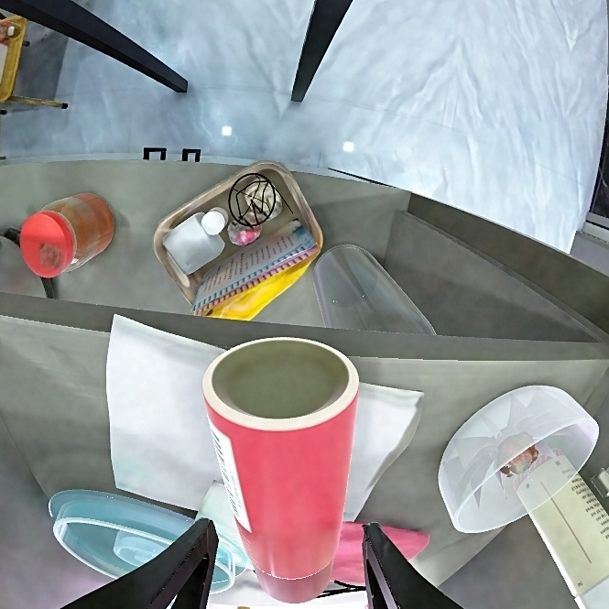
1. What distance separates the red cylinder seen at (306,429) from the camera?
2.3 inches
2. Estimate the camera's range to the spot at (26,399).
3.8 inches
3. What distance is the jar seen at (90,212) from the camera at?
15.1 inches
